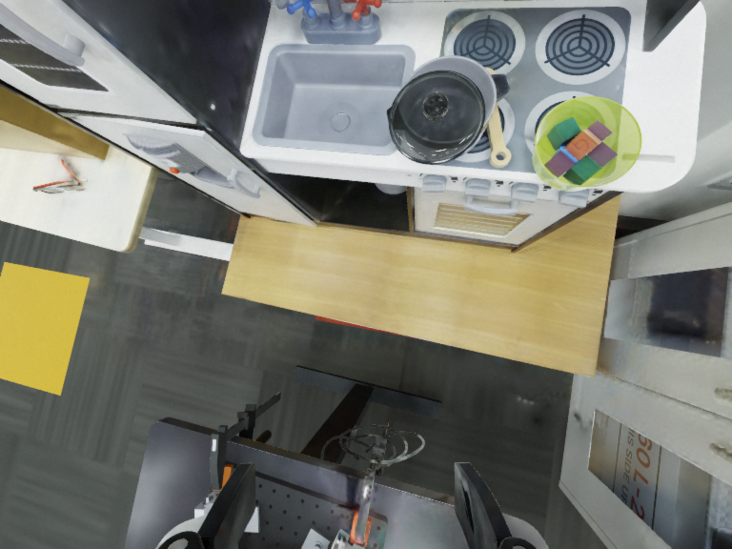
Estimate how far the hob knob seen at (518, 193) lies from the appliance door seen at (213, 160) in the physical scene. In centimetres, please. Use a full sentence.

Measured point to point, the appliance door seen at (213, 160) and the hob knob seen at (518, 193) are 53.1 cm apart.

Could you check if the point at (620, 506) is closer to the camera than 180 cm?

yep

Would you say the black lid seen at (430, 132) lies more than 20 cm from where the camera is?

yep

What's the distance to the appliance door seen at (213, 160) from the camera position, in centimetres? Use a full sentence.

The appliance door seen at (213, 160) appears at a camera distance of 54.1 cm.

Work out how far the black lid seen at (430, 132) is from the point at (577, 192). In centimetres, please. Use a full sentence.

The black lid seen at (430, 132) and the point at (577, 192) are 25.1 cm apart.

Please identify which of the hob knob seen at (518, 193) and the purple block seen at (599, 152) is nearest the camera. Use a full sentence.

Of the purple block seen at (599, 152) and the hob knob seen at (518, 193), the one nearer the lens is the purple block.

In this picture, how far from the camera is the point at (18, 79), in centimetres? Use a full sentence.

The picture puts the point at (18, 79) at a depth of 41.4 cm.

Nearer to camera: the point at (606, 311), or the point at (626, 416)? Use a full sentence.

Of the point at (606, 311) and the point at (626, 416), the shallower in depth is the point at (626, 416).

